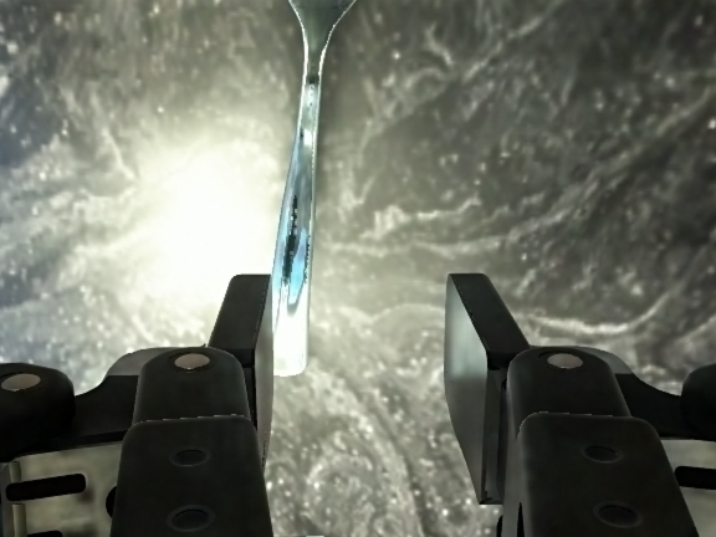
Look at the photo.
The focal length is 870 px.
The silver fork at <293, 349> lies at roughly 28.9 cm from the camera.
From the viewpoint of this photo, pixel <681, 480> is 9.7 cm away.
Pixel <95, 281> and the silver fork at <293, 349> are 6.8 cm apart.
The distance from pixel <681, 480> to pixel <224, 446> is 5.3 cm.
